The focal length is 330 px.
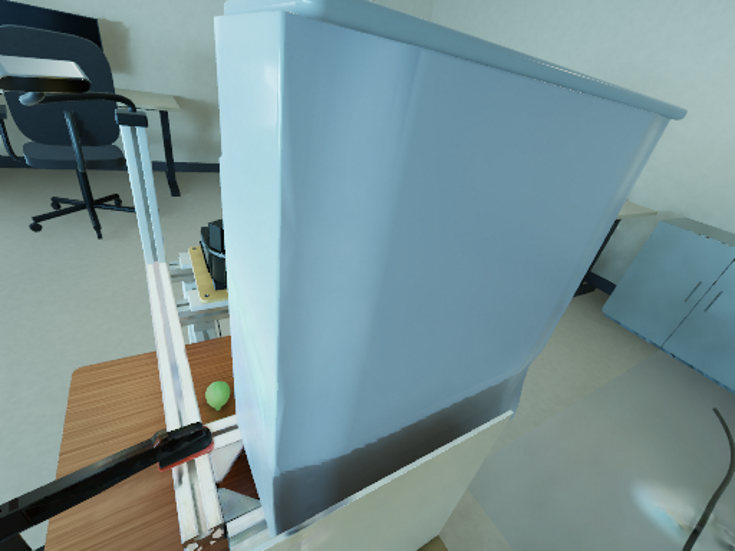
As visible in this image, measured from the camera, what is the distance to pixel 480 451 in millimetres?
403

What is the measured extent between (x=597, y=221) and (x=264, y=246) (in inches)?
12.72

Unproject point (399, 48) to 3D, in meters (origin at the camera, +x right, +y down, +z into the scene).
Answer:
(0.014, -0.100, 0.147)

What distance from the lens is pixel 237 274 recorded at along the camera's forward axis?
0.28 m

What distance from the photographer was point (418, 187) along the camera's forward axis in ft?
0.62

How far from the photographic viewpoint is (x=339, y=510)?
274 mm

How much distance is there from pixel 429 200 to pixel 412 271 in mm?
50

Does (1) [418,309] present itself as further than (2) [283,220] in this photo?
Yes

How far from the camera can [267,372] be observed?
9.28 inches

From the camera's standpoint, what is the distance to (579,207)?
0.979 feet

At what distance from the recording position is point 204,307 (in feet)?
2.04

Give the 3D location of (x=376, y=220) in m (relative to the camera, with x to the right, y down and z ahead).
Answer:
(0.005, -0.031, 0.188)

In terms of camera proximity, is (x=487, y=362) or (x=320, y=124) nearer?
(x=320, y=124)

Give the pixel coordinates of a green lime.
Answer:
(221, 396)

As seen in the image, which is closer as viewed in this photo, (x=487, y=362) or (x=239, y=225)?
(x=239, y=225)

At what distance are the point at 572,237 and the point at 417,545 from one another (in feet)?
1.63

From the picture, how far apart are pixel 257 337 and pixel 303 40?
0.619ft

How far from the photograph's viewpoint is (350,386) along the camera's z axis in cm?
25.6
